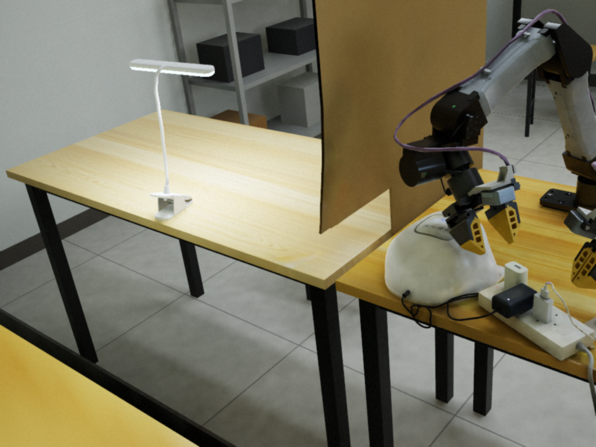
The additional distance from the camera to the spot at (x=368, y=410), beyond the black power adapter at (x=521, y=295), is 0.4 meters.
The camera is separated from the white usb charger at (x=545, y=308) by 1.1 meters.
The depth of the black cable at (x=451, y=300) is 1.2 meters.
Of the spot at (x=411, y=64) and the spot at (x=450, y=410), the camera is closer to the spot at (x=411, y=64).
